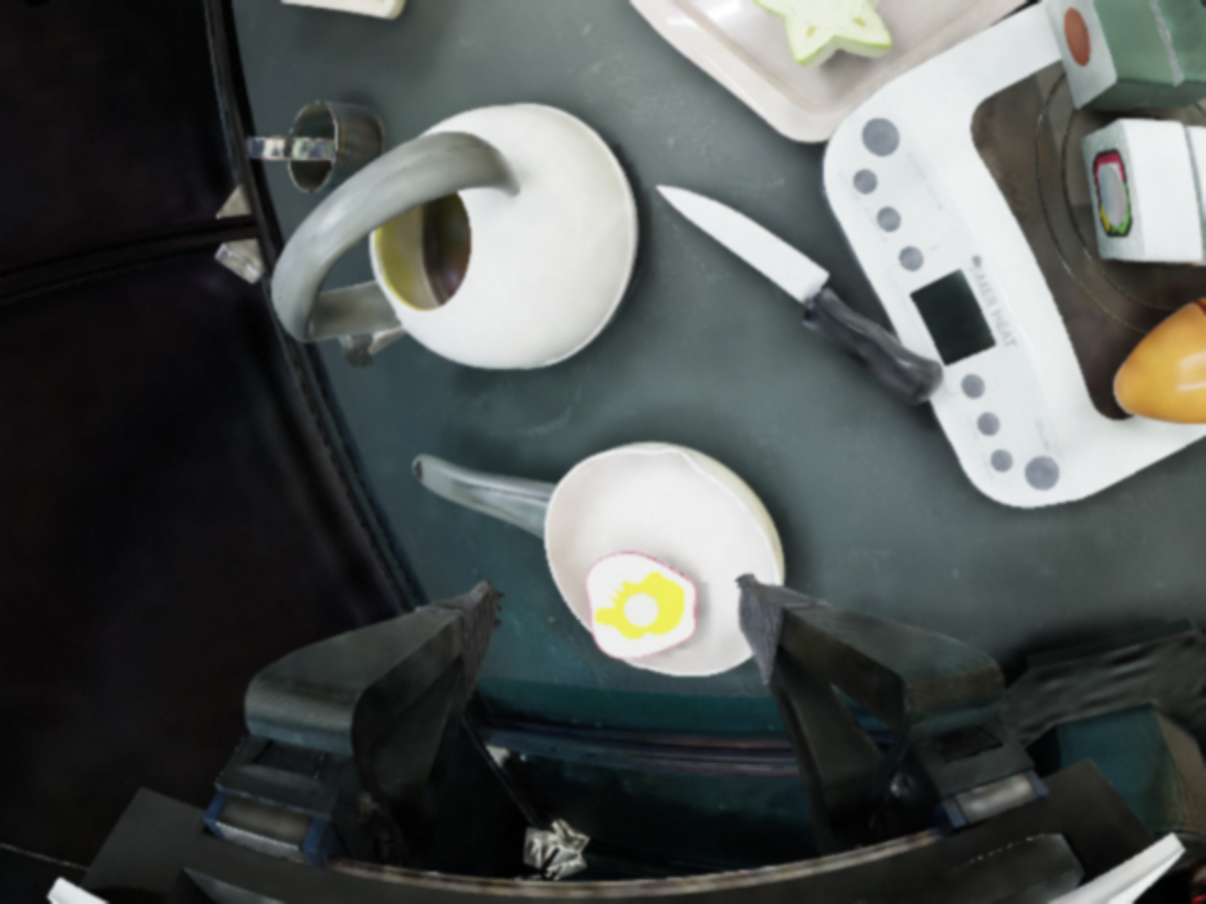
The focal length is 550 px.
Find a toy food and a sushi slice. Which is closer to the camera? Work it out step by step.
Toy food: at (643, 607), depth ≈ 25.3 cm
Sushi slice: at (1088, 68), depth ≈ 8.1 cm
Comparison: 8.1 < 25.3
Closer: sushi slice
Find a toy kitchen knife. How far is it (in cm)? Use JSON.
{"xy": [911, 377], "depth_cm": 16.1}
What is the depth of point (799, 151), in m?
0.178
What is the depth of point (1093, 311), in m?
0.120
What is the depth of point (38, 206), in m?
0.192
